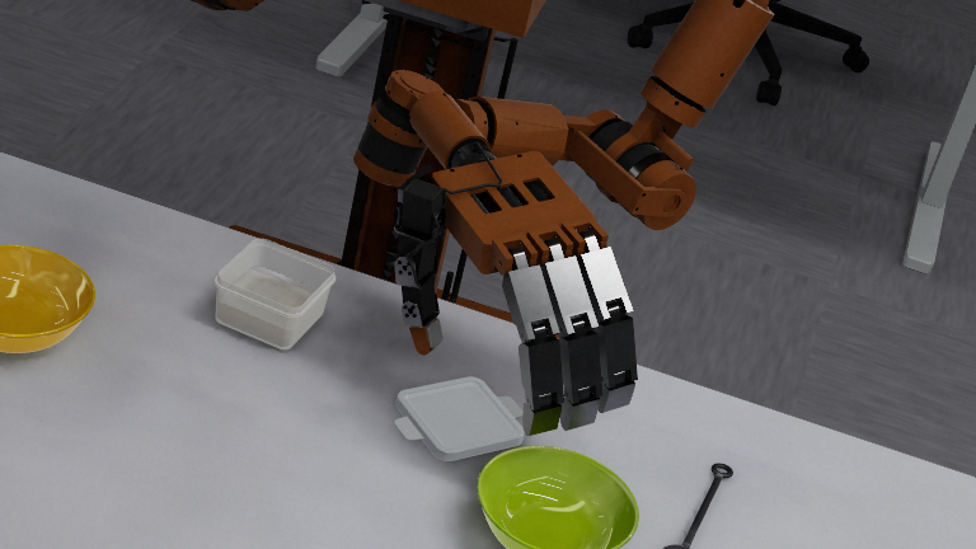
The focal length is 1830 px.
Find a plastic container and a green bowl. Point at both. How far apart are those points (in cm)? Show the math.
Plastic container: pixel (245, 319), depth ≈ 183.4 cm
Green bowl: pixel (590, 515), depth ≈ 171.0 cm
Gap in the image plane ≈ 38.3 cm
Depth gap = 183.4 - 171.0 = 12.4 cm
Total distance = √(gap in the image plane² + depth gap²) = √(38.3² + 12.4²) = 40.3 cm
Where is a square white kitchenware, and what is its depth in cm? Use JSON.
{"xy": [459, 432], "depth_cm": 177.3}
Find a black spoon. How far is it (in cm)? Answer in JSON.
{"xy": [702, 512], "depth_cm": 174.2}
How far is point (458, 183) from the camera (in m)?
1.741
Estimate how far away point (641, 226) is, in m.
3.709
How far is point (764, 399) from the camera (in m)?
3.294
